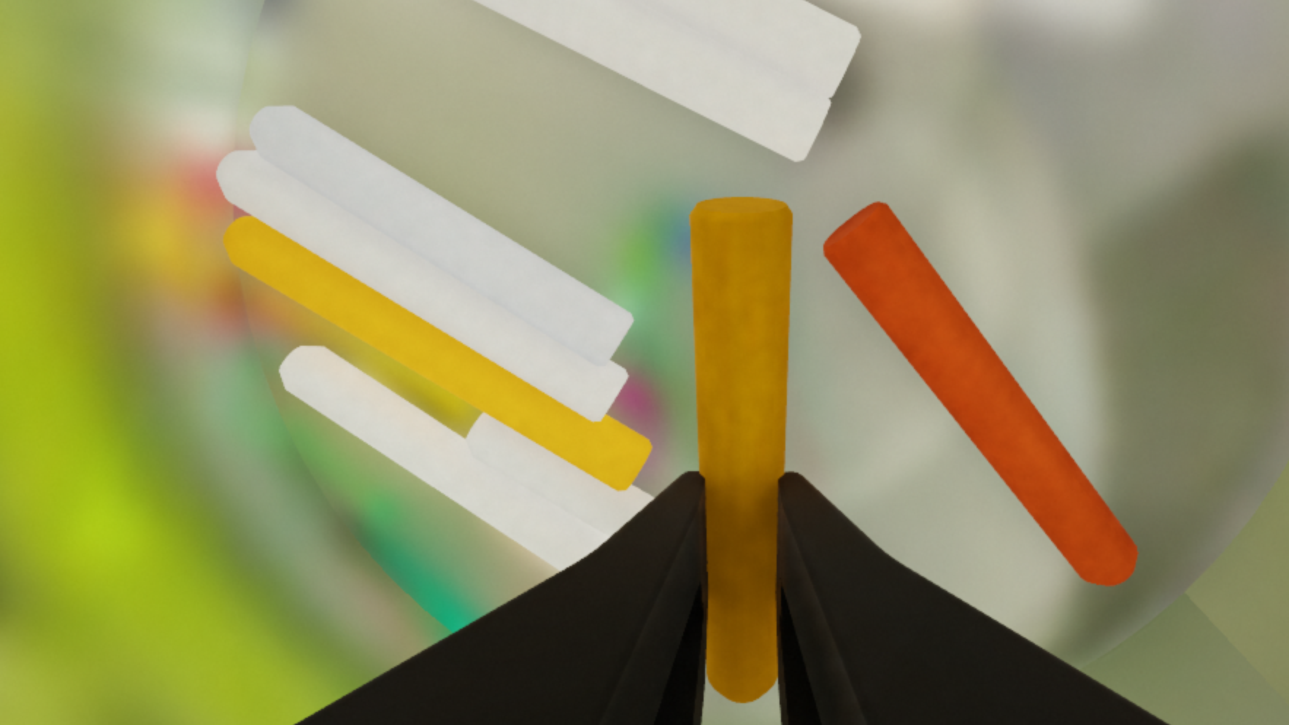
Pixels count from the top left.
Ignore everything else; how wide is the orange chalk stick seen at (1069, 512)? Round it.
around 1 centimetre
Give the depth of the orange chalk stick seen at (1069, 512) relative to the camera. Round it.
around 11 centimetres
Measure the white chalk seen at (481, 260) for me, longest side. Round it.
around 6 centimetres
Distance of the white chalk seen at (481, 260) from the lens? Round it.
around 11 centimetres
